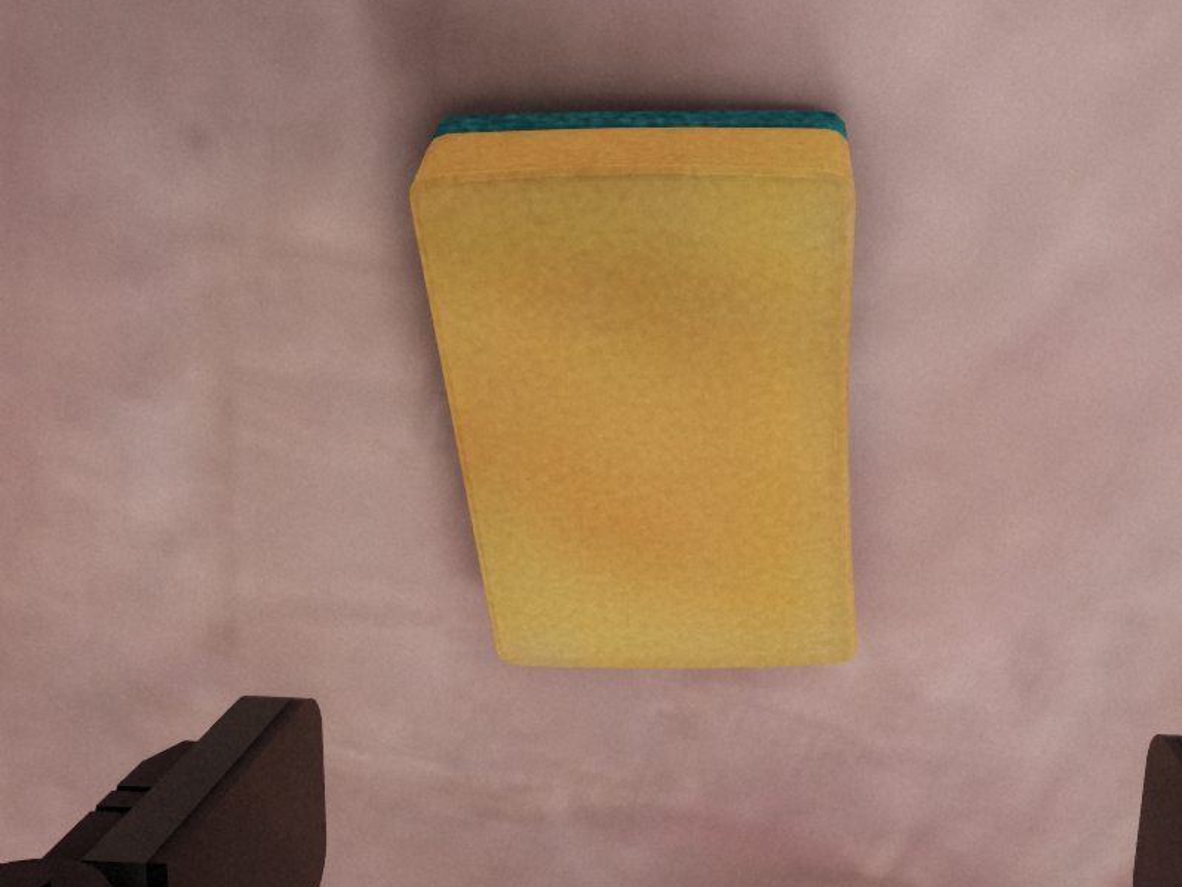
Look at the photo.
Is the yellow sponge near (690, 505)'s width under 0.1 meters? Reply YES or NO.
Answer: YES
